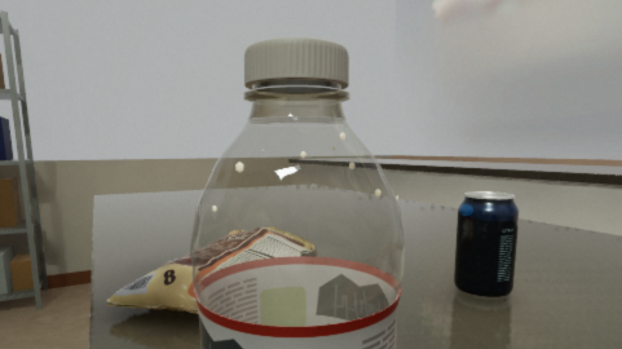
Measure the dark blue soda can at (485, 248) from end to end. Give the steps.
Actual size ≈ 12.5 cm
Endpoints: (481, 299), (490, 192)
Apparent size = √((490 - 481)² + (299 - 192)²) = 107 px
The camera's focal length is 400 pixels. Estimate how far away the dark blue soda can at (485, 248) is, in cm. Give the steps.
Depth = focal length · actual size / apparent size = 400 · 12.5 / 107 = 46.7 cm
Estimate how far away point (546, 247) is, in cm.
71.6
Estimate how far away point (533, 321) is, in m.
0.413
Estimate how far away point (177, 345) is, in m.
0.364
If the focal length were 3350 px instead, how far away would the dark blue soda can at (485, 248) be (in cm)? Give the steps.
Depth = focal length · actual size / apparent size = 3350 · 12.5 / 107 = 391.4 cm
